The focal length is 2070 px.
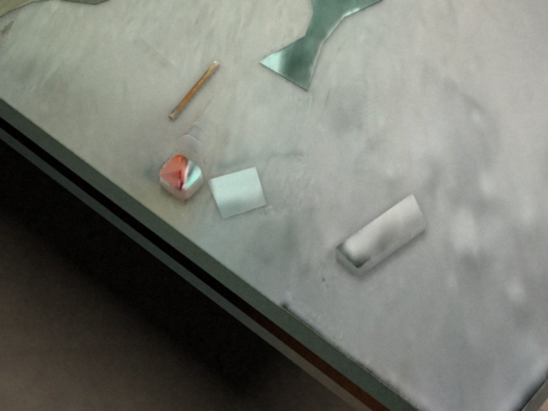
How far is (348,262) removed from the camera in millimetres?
3641

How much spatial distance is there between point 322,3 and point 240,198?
0.435 m

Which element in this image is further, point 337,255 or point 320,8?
point 320,8

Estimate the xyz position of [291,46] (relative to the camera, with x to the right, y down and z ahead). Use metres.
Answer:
(0.033, -0.297, 3.868)

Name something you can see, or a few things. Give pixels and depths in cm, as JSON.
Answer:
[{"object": "small grey rectangular block", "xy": [389, 230], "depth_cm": 365.6}, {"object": "thin golden-brown rod", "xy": [180, 108], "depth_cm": 381.4}, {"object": "small pale flat square", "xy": [237, 198], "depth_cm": 373.1}]

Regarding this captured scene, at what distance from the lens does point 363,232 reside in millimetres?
3656

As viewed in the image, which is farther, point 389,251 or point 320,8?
point 320,8

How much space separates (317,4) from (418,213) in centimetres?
49.1

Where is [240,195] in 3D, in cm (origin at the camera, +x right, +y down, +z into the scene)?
(-6.1, -1.7, 373.3)

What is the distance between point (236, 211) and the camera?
371.9 cm

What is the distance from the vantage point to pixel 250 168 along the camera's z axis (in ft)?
12.327

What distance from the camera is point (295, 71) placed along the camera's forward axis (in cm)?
384.2

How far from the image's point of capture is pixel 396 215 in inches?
144.44

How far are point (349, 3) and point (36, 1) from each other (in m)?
0.596

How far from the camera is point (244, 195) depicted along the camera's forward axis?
12.246 feet

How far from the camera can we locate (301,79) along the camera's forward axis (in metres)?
3.834

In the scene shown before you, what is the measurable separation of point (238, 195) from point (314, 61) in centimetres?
30.8
